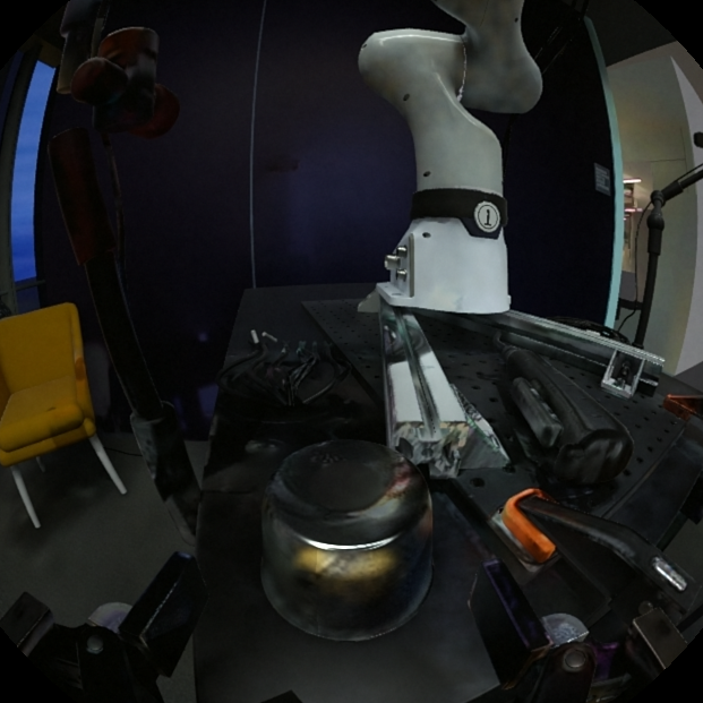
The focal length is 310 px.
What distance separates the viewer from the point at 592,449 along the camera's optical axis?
12.3cm

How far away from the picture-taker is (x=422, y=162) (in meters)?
0.313

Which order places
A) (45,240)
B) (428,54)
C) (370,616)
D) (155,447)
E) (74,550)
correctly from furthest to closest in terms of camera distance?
1. (45,240)
2. (74,550)
3. (428,54)
4. (155,447)
5. (370,616)

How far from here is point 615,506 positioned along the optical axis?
0.115 meters

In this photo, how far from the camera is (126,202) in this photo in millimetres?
985

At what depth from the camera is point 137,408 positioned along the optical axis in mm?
142

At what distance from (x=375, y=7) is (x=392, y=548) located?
1.865 metres

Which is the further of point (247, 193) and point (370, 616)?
point (247, 193)

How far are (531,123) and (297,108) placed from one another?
118.6cm

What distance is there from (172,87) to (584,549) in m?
1.698

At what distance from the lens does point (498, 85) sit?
9.78 inches

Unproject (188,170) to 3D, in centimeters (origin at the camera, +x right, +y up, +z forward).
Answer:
(-67.5, 74.6, 100.0)

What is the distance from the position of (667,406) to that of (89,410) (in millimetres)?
1476

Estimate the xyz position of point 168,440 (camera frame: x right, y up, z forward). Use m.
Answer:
(-0.105, -0.051, 0.150)

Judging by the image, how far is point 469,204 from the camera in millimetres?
293

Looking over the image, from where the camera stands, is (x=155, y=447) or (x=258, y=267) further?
(x=258, y=267)

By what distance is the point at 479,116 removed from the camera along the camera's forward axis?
1.079 m
